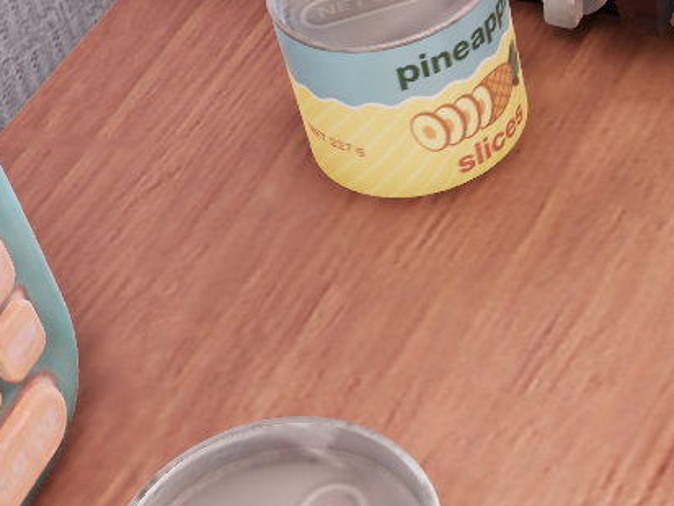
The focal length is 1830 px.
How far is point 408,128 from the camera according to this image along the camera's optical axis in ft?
1.64

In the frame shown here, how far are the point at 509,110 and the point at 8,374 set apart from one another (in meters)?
0.16

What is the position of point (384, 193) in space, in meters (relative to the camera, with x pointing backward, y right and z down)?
(-0.520, 0.013, -0.017)

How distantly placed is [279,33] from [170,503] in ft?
0.58

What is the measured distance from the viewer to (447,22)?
48.2 centimetres

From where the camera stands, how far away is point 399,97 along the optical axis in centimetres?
49.3

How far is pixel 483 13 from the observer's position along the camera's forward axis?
49.1 centimetres

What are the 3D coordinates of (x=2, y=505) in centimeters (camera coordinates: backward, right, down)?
(-44.9, -8.2, 6.2)

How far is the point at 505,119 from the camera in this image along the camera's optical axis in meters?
0.52

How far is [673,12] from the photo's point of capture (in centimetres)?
51.9

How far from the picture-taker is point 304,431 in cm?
36.3

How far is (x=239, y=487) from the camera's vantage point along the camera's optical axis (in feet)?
1.19

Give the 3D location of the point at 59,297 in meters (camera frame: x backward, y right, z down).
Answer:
(-0.464, -0.070, 0.011)

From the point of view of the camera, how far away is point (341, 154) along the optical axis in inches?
20.34
